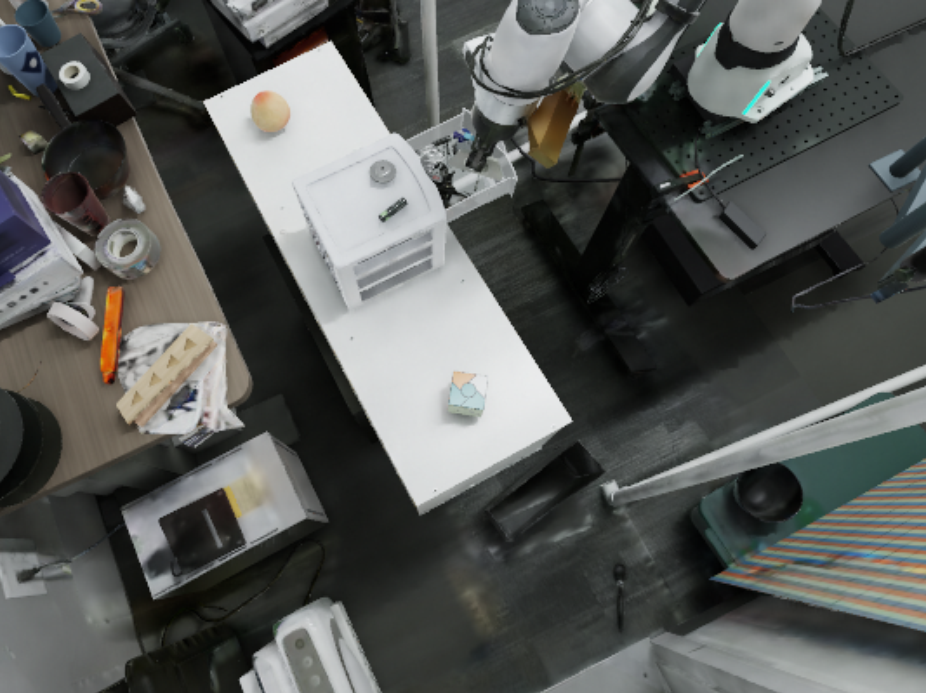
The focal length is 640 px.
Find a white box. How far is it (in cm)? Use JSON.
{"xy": [30, 280], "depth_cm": 114.5}
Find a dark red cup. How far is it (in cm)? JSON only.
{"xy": [73, 197], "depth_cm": 126.4}
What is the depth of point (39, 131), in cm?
140.6
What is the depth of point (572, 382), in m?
1.88
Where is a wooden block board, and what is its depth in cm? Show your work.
Position in the image: (157, 386)
Edge pixels: (125, 420), (205, 333)
Size in pixels = √((205 − 125)² + (420 − 333)²) = 118 px
Actual size ≈ 20.8 cm
Depth = focal length × actual size ÷ size in pixels = 640 × 20.8 ÷ 118 = 112.8 cm
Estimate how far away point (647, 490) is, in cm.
144.5
